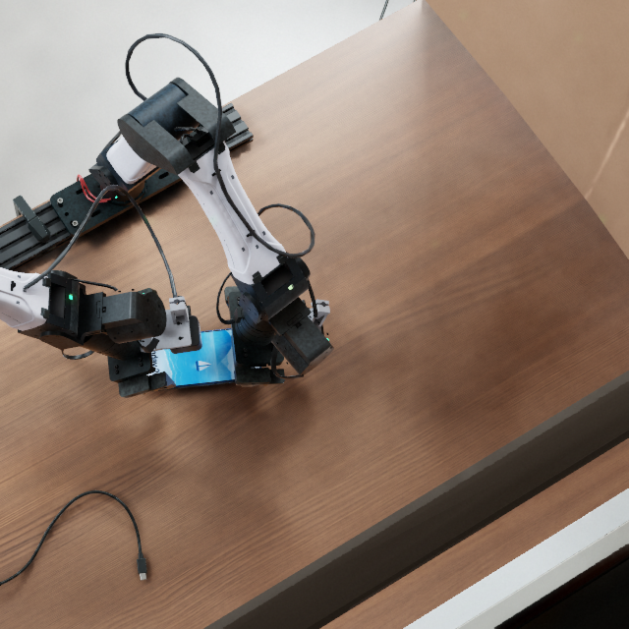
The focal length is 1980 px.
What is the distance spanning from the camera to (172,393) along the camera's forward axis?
106.15 inches

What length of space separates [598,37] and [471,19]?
34.0 centimetres

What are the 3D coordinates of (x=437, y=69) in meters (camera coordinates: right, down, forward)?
(0.180, -0.357, 2.880)

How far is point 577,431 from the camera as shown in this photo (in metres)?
1.377

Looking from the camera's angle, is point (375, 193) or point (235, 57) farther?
point (235, 57)

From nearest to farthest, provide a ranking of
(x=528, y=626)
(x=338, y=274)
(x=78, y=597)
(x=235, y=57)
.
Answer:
(x=528, y=626)
(x=78, y=597)
(x=338, y=274)
(x=235, y=57)

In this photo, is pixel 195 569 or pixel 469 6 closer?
pixel 195 569

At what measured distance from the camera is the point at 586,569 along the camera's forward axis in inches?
89.05

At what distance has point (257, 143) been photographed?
9.268ft

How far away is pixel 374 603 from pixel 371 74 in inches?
30.50

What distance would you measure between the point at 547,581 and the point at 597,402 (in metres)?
0.905

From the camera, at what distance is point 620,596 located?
89.59 inches

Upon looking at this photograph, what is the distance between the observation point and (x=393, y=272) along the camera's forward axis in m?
2.773

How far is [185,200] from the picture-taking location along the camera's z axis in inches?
109.85

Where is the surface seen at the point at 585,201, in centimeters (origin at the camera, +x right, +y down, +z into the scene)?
(38.7, -16.1, 282.5)

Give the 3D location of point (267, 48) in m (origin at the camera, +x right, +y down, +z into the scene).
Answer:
(-0.087, -0.496, 3.691)

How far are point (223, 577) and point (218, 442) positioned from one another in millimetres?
185

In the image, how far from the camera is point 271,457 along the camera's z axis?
2.675m

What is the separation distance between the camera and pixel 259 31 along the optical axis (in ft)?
12.144

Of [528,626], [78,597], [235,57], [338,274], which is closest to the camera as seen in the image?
[528,626]

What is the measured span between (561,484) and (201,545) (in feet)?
1.623

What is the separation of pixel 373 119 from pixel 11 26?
108.3cm

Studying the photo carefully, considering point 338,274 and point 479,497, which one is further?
point 338,274
